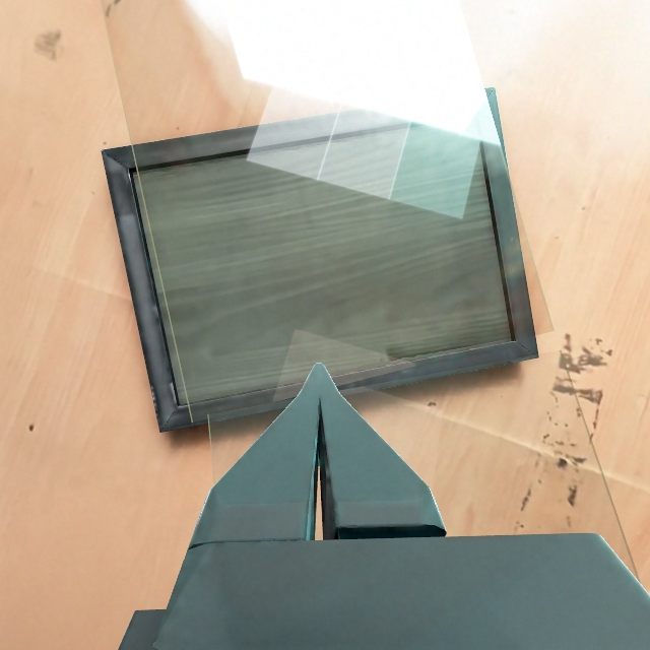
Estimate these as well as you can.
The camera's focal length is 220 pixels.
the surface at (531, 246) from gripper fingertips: 26 centimeters
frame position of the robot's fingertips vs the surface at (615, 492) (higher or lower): higher
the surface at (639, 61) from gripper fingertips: 45 centimeters
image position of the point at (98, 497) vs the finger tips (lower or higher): lower
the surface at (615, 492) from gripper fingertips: 36 centimeters
